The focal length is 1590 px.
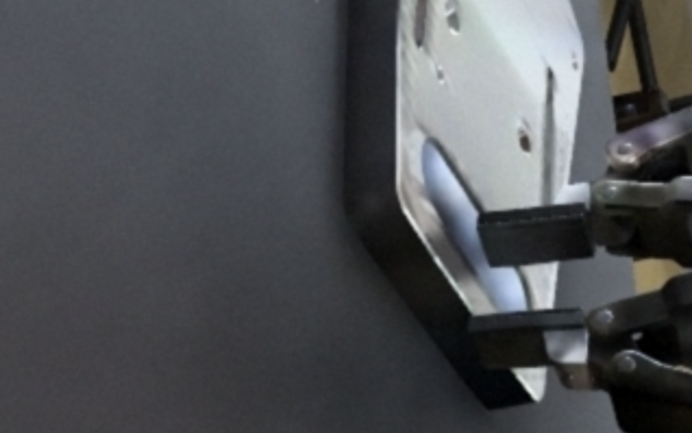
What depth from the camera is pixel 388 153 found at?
0.484 m

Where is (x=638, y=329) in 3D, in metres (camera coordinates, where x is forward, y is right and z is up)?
(0.478, 0.088, -0.034)

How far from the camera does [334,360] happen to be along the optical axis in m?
0.455

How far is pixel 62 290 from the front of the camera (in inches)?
13.55

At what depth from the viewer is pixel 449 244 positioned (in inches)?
19.80

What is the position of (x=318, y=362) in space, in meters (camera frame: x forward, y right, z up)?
(0.446, -0.008, -0.041)

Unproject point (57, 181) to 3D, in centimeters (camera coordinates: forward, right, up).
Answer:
(35.2, -6.4, 0.8)

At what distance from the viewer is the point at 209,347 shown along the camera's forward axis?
15.54 inches

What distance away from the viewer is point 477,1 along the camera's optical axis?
23.07 inches

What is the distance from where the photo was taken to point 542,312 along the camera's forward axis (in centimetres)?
49.3

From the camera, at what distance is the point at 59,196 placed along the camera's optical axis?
351 millimetres

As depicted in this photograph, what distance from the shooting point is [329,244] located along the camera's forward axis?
0.470 m
